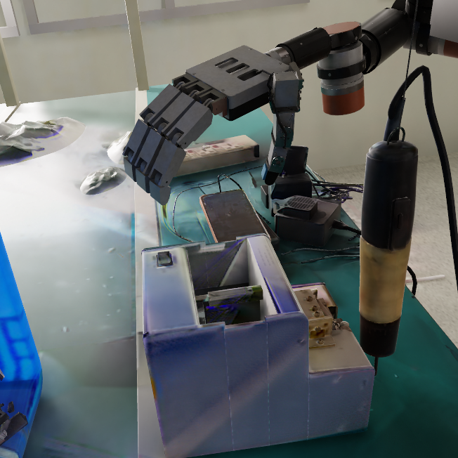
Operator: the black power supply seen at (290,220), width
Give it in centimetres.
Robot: 6.9 centimeters
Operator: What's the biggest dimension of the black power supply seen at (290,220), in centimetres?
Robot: 10.9 centimeters
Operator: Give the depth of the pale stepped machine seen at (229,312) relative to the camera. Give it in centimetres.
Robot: 43.4 centimeters
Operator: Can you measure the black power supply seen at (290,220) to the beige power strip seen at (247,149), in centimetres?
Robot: 33.9 centimeters
